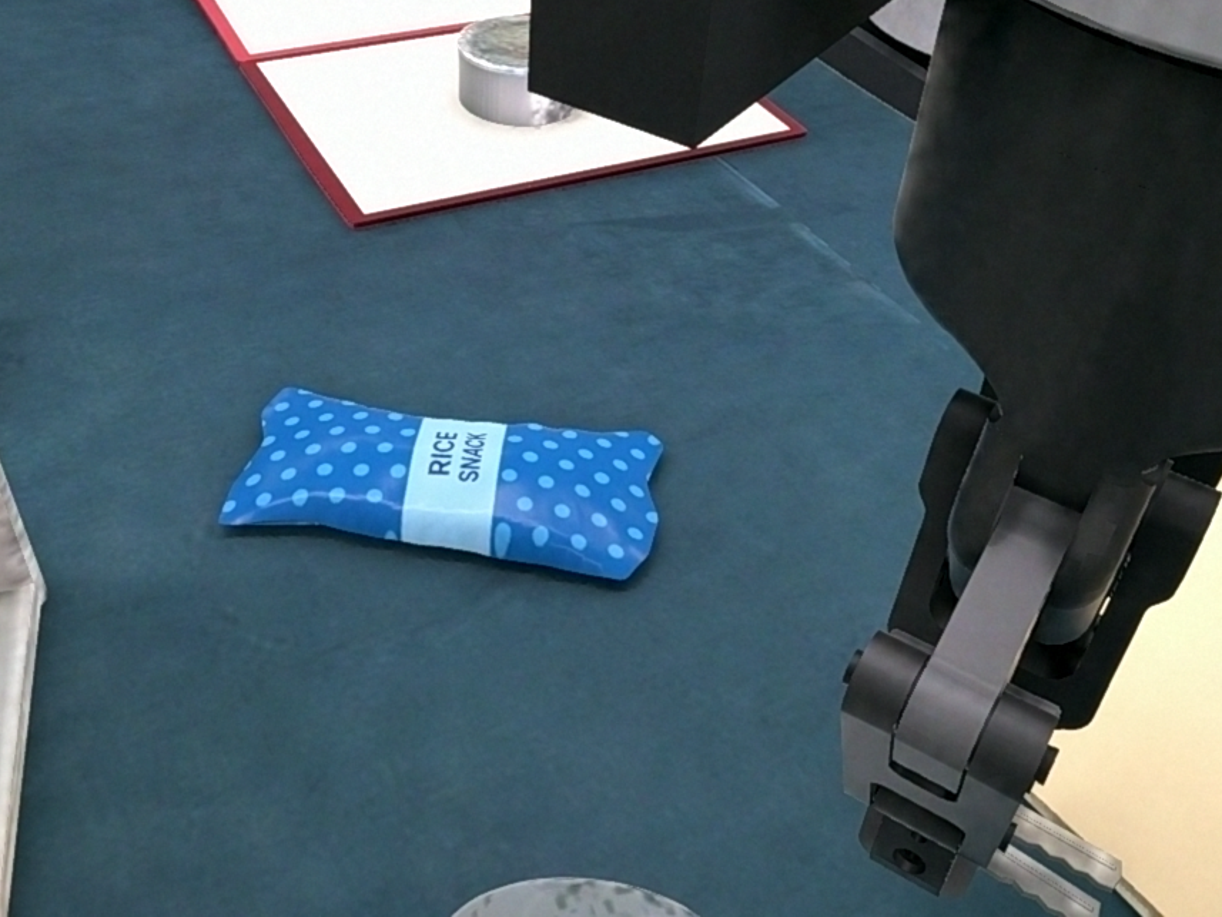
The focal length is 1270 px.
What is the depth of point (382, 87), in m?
0.59
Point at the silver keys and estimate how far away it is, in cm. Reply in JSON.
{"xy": [1108, 866], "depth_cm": 25.0}
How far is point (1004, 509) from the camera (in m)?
0.17
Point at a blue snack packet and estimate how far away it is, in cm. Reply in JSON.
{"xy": [536, 469], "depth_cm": 37.9}
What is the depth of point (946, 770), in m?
0.16
